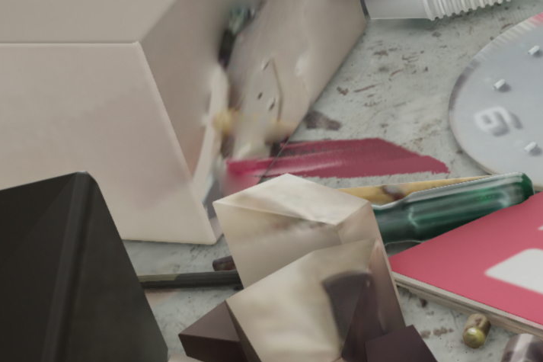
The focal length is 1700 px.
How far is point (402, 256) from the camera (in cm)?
85.2
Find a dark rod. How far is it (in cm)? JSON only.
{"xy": [147, 285], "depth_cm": 90.3}
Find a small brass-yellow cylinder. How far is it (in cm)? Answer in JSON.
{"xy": [475, 324], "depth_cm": 79.7}
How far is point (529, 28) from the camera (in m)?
1.011
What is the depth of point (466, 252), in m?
0.838
